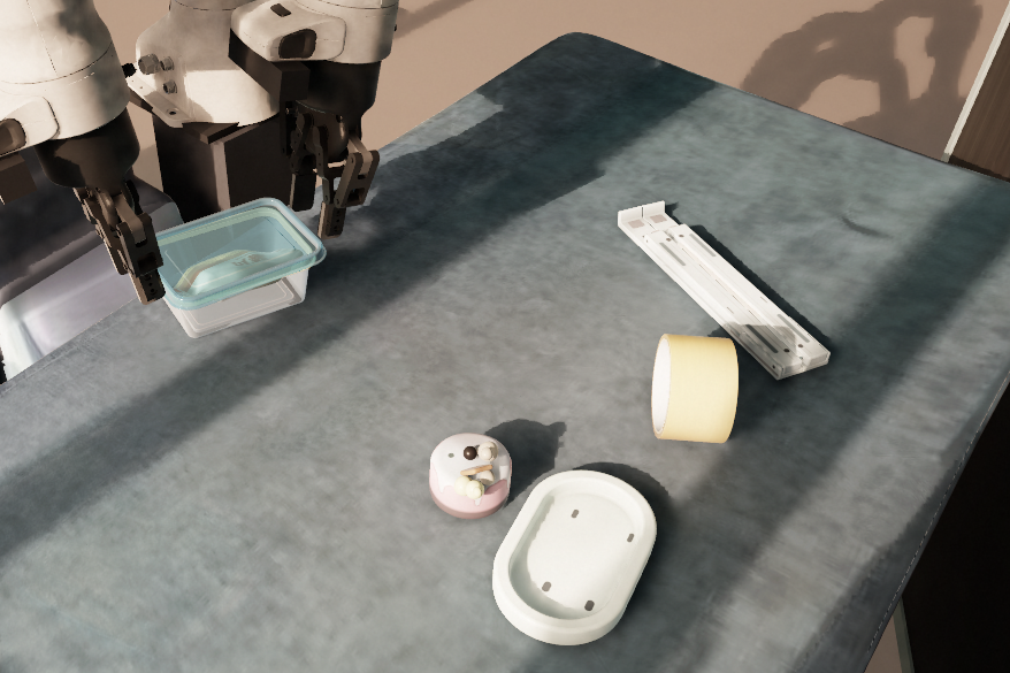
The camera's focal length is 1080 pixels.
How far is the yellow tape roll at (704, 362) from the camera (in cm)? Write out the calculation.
True size ≈ 8.7 cm
Opposite edges: (691, 440), (698, 335)
Apparent size = √((698 − 691)² + (440 − 335)²) = 105 px
Distance from the camera = focal length × true size ÷ apparent size = 1080 × 8.7 ÷ 105 = 89.5 cm
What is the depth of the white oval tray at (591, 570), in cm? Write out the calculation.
True size ≈ 10.2 cm
Opposite edges: (512, 526), (634, 587)
Apparent size = √((634 − 512)² + (587 − 526)²) = 136 px
Distance from the camera = focal length × true size ÷ apparent size = 1080 × 10.2 ÷ 136 = 81.0 cm
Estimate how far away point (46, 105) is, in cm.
75.3
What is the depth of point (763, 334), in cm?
101.4
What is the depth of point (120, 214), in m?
0.82
